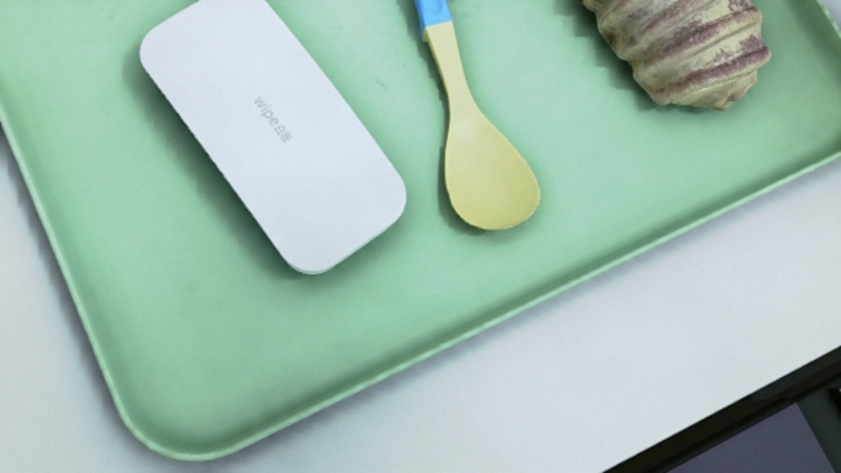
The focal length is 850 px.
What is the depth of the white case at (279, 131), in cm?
37.3
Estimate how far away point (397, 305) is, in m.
0.37
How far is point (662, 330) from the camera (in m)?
0.39
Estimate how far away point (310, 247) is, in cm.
34.7
